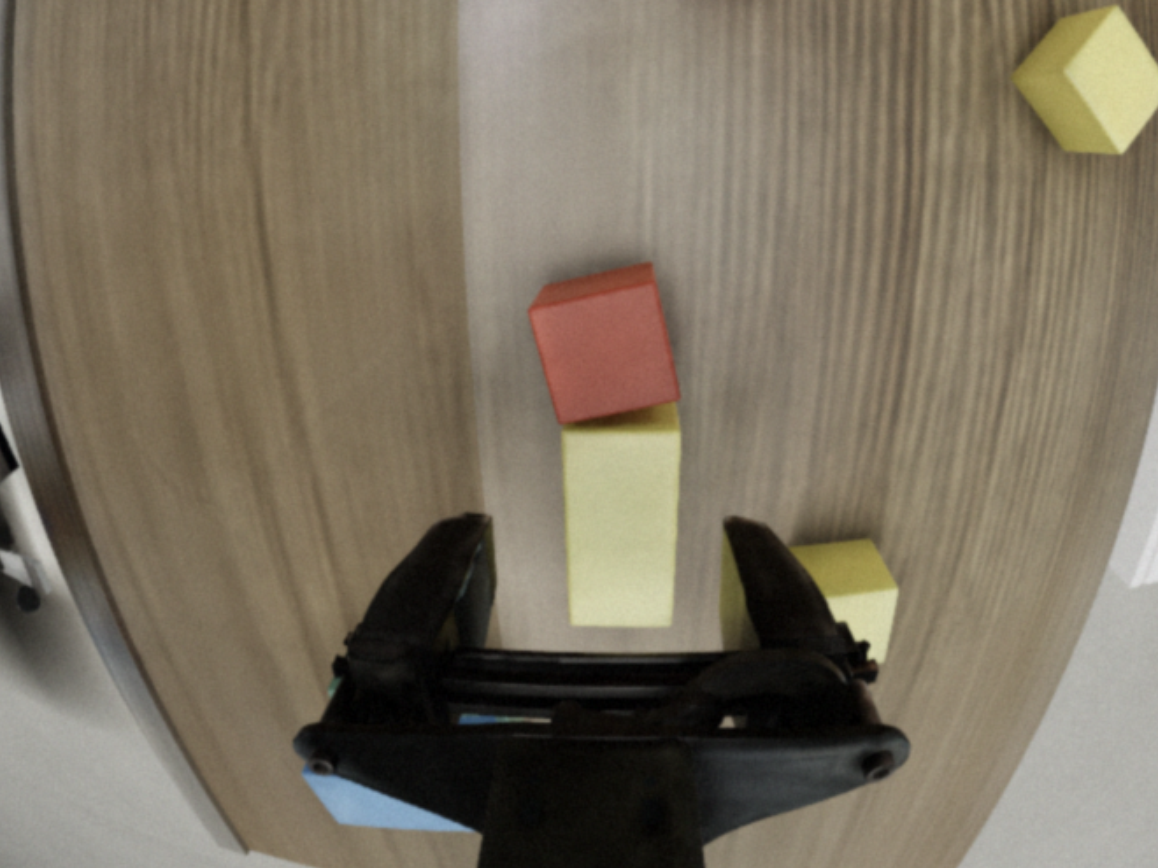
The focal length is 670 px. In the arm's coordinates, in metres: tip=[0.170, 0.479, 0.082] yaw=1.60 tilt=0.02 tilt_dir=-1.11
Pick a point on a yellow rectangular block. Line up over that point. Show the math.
Yellow rectangular block: pixel (599, 491)
Going straight down, the gripper lands at: (608, 532)
Offset right in the picture ≈ -0.002 m
Offset up in the picture ≈ 0.012 m
Picture right, in the arm's axes = (cos(yaw), sin(yaw)) = (cos(1.60), sin(1.60)) = (-0.029, 1.000)
Picture up, in the arm's axes = (-sin(yaw), cos(yaw)) = (-1.000, -0.029)
Move = offset right × picture right + offset up × picture up = -0.002 × (-0.029, 1.000) + 0.012 × (-1.000, -0.029) = (-0.012, -0.002) m
Goal = tip + move = (0.170, 0.479) + (-0.012, -0.002) = (0.158, 0.477) m
Distance to move = √((-0.012)² + (-0.002)²) = 0.012 m
Lined up to begin with (within 0.02 m)? 0.012 < 0.02, so yes
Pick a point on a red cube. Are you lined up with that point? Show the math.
Red cube: pixel (621, 337)
Going straight down, the gripper lands at: (608, 532)
Offset right in the picture ≈ 0.003 m
Offset up in the picture ≈ 0.051 m
Picture right, in the arm's axes = (cos(yaw), sin(yaw)) = (cos(1.60), sin(1.60)) = (-0.029, 1.000)
Picture up, in the arm's axes = (-sin(yaw), cos(yaw)) = (-1.000, -0.029)
Move = offset right × picture right + offset up × picture up = 0.003 × (-0.029, 1.000) + 0.051 × (-1.000, -0.029) = (-0.051, 0.002) m
Goal = tip + move = (0.170, 0.479) + (-0.051, 0.002) = (0.119, 0.481) m
Distance to move = √((-0.051)² + 0.002²) = 0.051 m
Lined up (within 0.02 m)? 0.051 ≥ 0.02, so no
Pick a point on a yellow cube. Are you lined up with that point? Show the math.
Yellow cube: pixel (1074, 85)
Going straight down, the gripper lands at: (608, 532)
Offset right in the picture ≈ 0.115 m
Offset up in the picture ≈ 0.116 m
Picture right, in the arm's axes = (cos(yaw), sin(yaw)) = (cos(1.60), sin(1.60)) = (-0.029, 1.000)
Picture up, in the arm's axes = (-sin(yaw), cos(yaw)) = (-1.000, -0.029)
Move = offset right × picture right + offset up × picture up = 0.115 × (-0.029, 1.000) + 0.116 × (-1.000, -0.029) = (-0.119, 0.112) m
Goal = tip + move = (0.170, 0.479) + (-0.119, 0.112) = (0.051, 0.591) m
Distance to move = √((-0.119)² + 0.112²) = 0.163 m
Lined up (within 0.02 m)? 0.163 ≥ 0.02, so no
